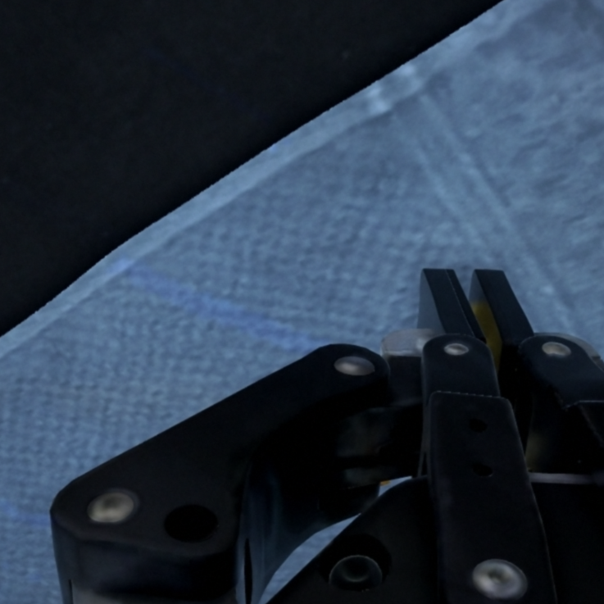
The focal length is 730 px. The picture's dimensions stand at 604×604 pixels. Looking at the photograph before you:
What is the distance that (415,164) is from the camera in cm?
18.2

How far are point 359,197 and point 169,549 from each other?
0.121 meters

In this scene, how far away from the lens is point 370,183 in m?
0.185

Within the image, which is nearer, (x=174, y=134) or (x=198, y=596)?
(x=198, y=596)

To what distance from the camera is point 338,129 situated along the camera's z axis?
18.1 cm

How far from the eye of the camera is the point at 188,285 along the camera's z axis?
201 millimetres

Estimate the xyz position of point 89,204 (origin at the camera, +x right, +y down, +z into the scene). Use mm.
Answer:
(-58, -27, 200)

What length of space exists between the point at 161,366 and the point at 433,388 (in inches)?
4.55

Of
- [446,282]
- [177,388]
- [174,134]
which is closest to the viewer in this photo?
[446,282]

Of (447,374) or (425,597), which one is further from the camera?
(447,374)

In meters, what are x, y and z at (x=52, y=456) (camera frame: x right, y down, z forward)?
(-0.078, 0.048, 0.230)

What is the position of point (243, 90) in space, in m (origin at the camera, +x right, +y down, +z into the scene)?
(-0.015, -0.053, 0.185)

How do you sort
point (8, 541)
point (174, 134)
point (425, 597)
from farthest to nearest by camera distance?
point (8, 541)
point (174, 134)
point (425, 597)

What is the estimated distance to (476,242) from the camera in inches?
7.49

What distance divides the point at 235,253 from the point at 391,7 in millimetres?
73

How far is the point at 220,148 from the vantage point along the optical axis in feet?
0.627

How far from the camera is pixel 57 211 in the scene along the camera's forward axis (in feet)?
0.661

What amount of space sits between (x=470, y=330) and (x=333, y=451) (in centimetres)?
3.7

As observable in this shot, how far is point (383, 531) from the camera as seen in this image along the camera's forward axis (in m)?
0.089

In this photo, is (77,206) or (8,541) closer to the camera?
(77,206)

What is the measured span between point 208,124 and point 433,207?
6.2 centimetres

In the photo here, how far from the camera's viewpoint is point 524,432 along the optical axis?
5.04 inches

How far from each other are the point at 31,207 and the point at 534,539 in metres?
0.167
